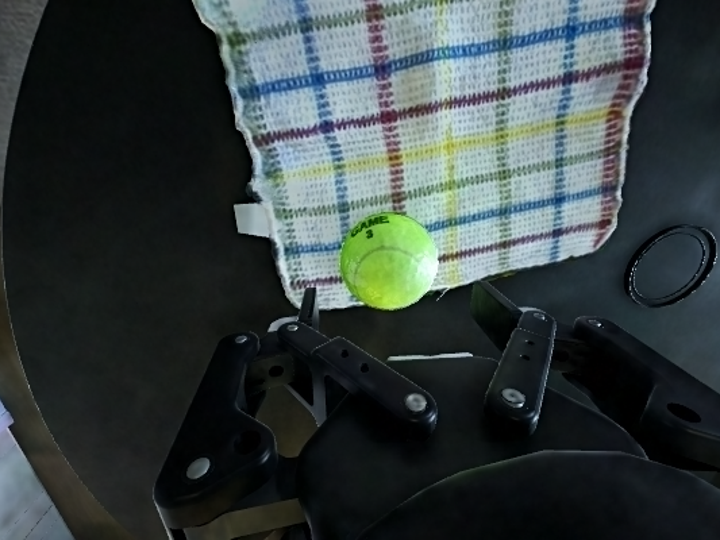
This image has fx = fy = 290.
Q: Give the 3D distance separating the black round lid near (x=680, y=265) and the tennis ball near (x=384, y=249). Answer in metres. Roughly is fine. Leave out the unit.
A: 0.30
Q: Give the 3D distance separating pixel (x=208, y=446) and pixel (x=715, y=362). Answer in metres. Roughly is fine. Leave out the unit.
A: 0.50
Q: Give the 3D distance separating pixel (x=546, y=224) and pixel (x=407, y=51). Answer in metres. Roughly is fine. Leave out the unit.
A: 0.17
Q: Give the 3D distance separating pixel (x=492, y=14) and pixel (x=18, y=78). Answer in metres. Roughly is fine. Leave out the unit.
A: 1.23
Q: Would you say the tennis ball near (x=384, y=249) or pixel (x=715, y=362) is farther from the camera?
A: pixel (x=715, y=362)
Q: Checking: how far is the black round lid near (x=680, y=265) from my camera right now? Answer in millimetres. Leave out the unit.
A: 273
